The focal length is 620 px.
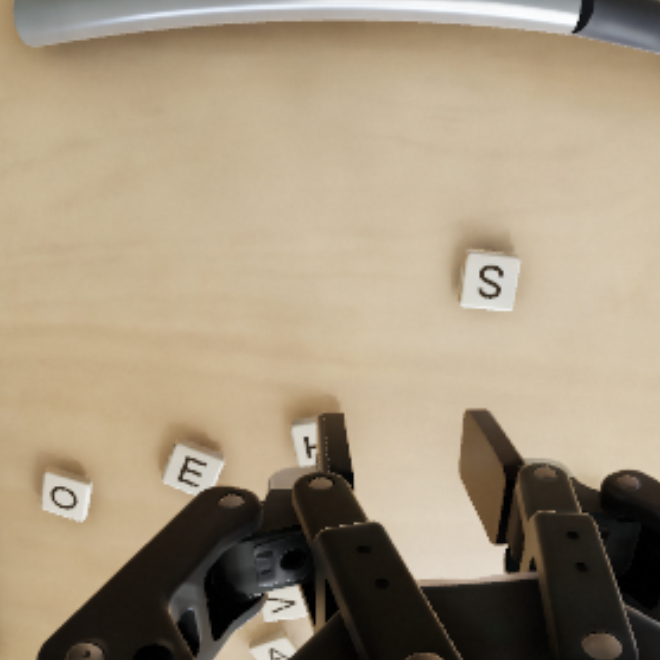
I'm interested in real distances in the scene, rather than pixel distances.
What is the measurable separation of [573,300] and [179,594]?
0.166m

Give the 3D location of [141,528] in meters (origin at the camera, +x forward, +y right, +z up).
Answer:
(0.225, -0.074, -0.077)

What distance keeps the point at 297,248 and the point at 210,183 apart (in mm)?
35

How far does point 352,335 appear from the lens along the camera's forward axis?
0.206 m

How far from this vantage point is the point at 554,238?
198 millimetres

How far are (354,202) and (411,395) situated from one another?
2.72 inches

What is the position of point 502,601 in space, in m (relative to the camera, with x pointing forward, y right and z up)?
(0.091, 0.028, -0.043)

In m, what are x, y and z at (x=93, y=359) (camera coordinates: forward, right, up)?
(0.204, -0.082, -0.009)

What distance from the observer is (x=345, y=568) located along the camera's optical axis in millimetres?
91

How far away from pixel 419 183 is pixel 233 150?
0.059 meters

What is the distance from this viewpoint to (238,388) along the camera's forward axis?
209mm

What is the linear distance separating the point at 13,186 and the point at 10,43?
49 mm

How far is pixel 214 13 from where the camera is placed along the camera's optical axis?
153 millimetres

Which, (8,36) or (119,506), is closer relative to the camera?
(8,36)

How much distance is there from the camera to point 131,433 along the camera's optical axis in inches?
8.38

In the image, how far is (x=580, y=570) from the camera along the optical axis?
0.089 m

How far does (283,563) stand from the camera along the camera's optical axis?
0.119 metres

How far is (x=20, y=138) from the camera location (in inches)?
7.08

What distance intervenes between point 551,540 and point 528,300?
0.399 feet
